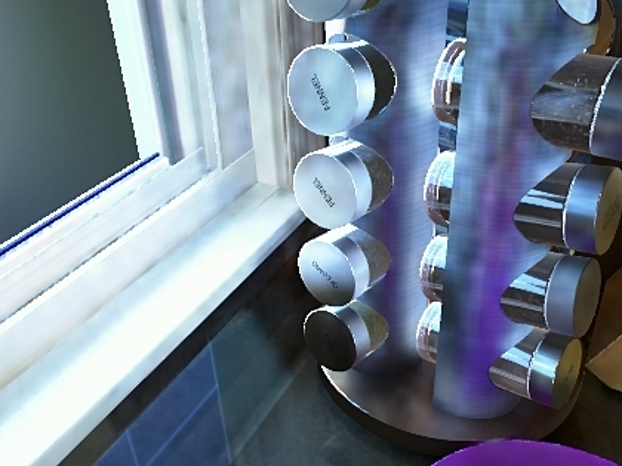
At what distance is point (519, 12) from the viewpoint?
258 millimetres

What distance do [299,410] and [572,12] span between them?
0.996 ft

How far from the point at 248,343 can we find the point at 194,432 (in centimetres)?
9.2

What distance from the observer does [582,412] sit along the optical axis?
43.4cm

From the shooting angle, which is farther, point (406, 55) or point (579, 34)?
point (406, 55)

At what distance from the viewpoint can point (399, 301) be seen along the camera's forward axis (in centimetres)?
39.6

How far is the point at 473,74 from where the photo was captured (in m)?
0.280

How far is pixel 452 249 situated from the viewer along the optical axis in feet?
1.100

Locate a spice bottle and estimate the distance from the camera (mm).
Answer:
(570,90), 270 mm

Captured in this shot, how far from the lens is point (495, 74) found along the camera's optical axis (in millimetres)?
275

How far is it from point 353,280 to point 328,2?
0.501 ft

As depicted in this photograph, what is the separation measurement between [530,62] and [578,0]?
0.057m

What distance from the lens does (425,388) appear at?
42.2 cm

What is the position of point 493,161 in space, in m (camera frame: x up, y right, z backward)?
(0.034, 0.087, -0.298)

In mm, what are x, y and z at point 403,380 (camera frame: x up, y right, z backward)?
(-102, 64, -428)

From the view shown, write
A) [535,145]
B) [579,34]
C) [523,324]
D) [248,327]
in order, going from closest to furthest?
[579,34] < [535,145] < [523,324] < [248,327]

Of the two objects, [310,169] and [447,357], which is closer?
[310,169]

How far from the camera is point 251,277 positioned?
1.775 feet

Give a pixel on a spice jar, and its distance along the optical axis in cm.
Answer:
[341,185], 32.6 cm
